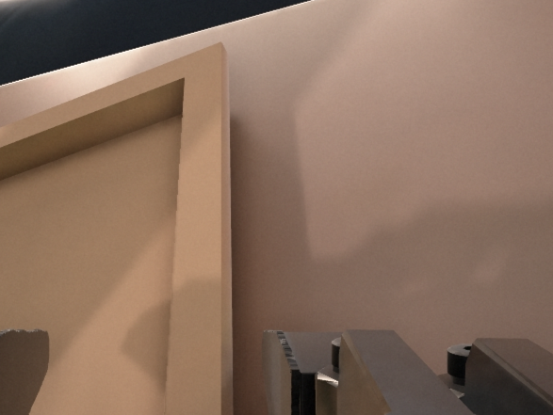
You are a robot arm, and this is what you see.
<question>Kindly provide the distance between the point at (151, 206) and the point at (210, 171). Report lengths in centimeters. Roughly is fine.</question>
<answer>Straight line: 2 cm.</answer>
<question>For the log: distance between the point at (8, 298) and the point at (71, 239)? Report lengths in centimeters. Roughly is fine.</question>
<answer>Approximately 2 cm.</answer>
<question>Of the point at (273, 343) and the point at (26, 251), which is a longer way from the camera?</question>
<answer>That would be the point at (26, 251).</answer>
